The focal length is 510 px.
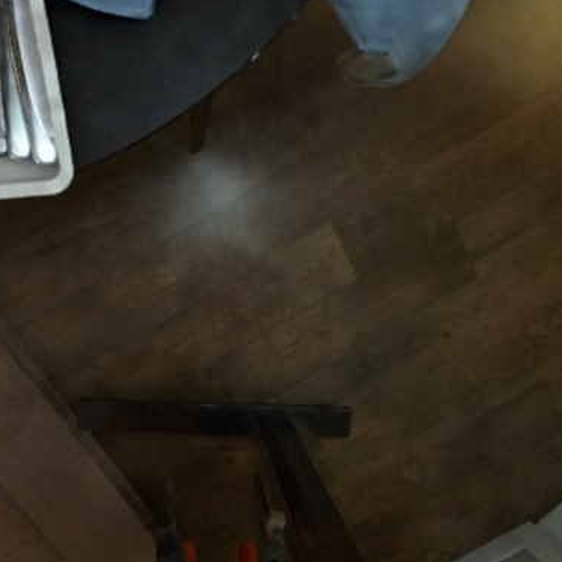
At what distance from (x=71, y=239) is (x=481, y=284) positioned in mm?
966

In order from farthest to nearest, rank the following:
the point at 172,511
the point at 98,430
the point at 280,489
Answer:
1. the point at 98,430
2. the point at 280,489
3. the point at 172,511

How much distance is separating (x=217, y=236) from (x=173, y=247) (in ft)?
0.328

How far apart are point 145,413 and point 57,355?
0.241 metres

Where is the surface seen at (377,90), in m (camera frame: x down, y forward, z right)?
(-0.388, 1.214, 0.201)

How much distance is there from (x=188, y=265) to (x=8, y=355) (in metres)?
0.458

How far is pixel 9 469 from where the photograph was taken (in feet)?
3.735

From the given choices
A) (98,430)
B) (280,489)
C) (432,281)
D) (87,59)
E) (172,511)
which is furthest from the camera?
(432,281)

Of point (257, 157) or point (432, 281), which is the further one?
point (432, 281)

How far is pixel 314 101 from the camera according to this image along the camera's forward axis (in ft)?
3.911

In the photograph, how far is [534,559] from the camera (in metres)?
1.297

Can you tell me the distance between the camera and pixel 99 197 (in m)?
1.129

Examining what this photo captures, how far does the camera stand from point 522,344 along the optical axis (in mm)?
1346

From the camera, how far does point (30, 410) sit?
3.725ft

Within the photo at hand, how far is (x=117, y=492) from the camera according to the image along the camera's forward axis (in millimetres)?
1192

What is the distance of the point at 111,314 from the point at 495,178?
0.934m

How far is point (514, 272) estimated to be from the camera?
4.328ft

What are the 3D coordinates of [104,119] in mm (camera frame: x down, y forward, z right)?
(-123, 433, -142)

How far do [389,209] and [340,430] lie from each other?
1.775 feet

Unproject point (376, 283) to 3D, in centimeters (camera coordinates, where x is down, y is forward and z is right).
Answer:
(1.7, 125.9, 22.3)

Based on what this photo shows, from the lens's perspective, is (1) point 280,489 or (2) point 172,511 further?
(1) point 280,489

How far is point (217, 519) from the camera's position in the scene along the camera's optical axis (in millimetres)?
1251
